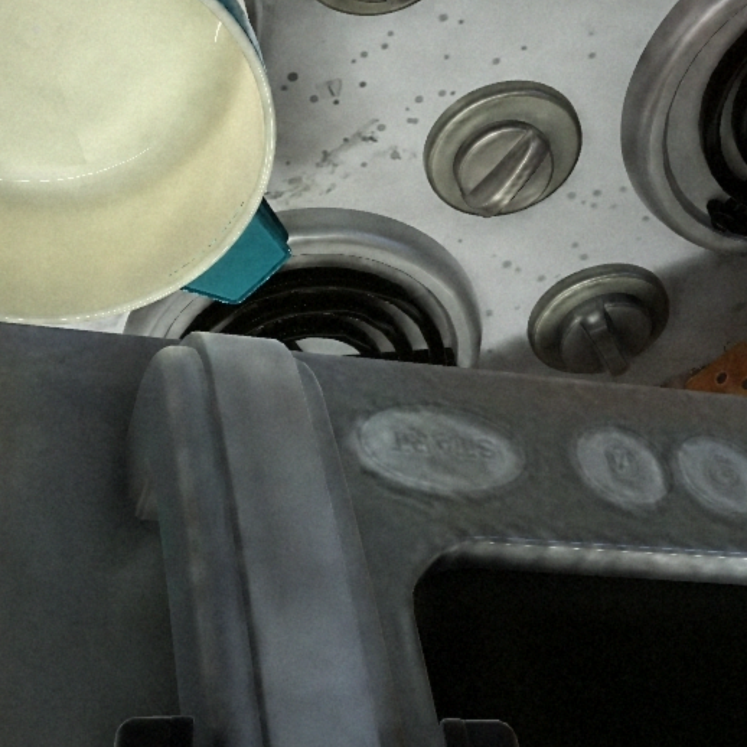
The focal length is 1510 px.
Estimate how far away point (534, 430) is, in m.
0.220
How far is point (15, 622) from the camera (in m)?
0.174
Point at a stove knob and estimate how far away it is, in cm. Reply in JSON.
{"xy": [609, 325], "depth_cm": 55.2}
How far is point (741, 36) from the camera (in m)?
0.470
